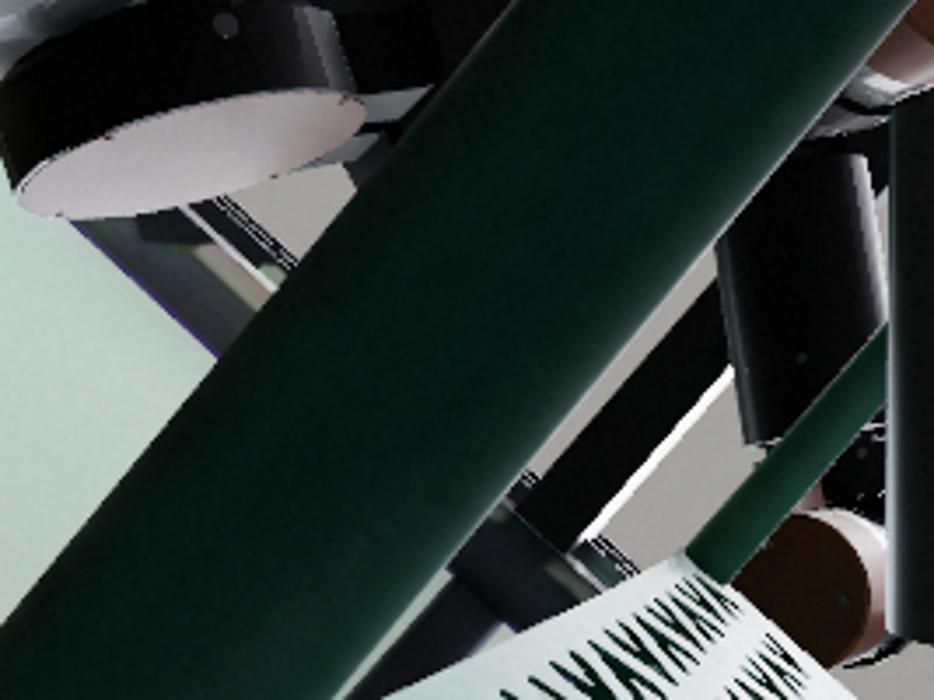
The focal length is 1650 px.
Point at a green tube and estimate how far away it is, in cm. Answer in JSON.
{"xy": [383, 425], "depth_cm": 9.8}
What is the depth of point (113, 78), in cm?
50.3
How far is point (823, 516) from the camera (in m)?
0.700
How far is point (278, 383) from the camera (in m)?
0.099
